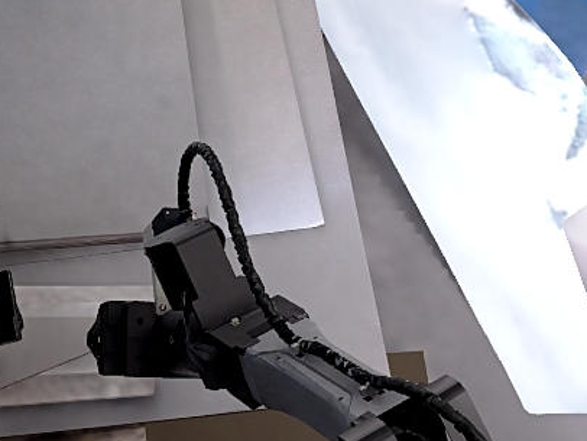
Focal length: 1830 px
more remote of the spot at pixel [489, 13] and the small offcut at [58, 311]	the spot at pixel [489, 13]
more remote of the large white sheet at [433, 99] and the flat rectangular board at [86, 389]	the large white sheet
more remote of the spot at pixel [174, 357] and the spot at pixel [181, 422]	the spot at pixel [181, 422]
